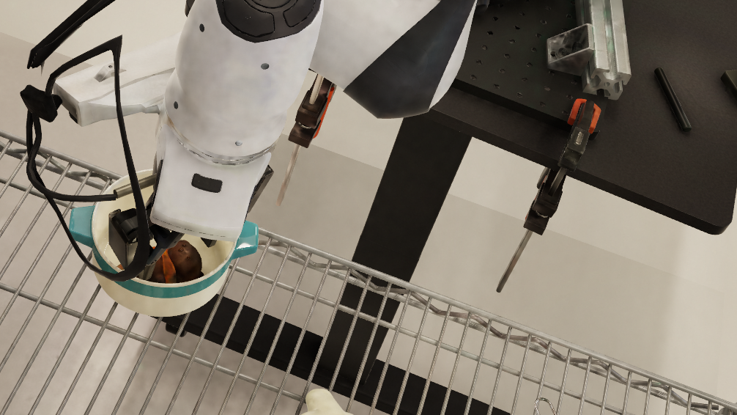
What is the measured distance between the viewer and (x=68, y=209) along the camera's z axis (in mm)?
1065

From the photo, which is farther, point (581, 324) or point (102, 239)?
point (581, 324)

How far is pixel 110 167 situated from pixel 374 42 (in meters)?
1.299

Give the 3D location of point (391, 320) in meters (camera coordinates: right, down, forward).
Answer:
(0.032, 0.154, 1.609)

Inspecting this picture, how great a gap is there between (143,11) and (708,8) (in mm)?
1205

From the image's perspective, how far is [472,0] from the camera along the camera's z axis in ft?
2.640

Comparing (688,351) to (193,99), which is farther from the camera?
(688,351)

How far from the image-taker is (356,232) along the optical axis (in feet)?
6.739

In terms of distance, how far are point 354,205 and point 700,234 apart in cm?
67.6

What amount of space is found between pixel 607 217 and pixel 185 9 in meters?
1.206

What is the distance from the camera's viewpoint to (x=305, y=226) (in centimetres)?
203.6

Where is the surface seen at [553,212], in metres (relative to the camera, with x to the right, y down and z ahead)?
(0.189, 0.005, 1.200)

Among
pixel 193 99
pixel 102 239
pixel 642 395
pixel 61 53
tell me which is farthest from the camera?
pixel 61 53

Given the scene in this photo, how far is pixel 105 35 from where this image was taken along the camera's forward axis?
220.2 centimetres

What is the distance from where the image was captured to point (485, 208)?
215.5cm

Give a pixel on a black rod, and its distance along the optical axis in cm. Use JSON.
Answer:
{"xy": [672, 99], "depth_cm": 127.8}

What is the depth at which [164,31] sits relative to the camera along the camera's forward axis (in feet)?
7.356

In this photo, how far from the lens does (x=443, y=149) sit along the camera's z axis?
4.406 ft
